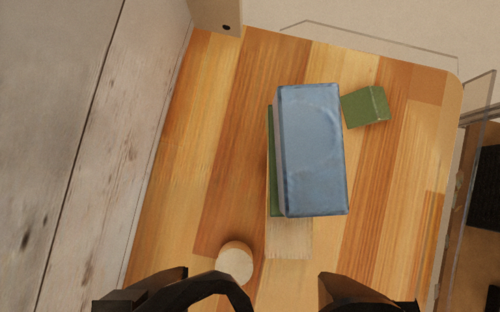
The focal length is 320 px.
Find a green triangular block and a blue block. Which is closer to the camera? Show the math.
Green triangular block: pixel (372, 100), depth ≈ 25.7 cm
Blue block: pixel (308, 149), depth ≈ 14.1 cm
Depths: 14.1 < 25.7
Answer: blue block
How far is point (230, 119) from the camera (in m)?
0.275
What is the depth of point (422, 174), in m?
0.273
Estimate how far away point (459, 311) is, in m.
0.623
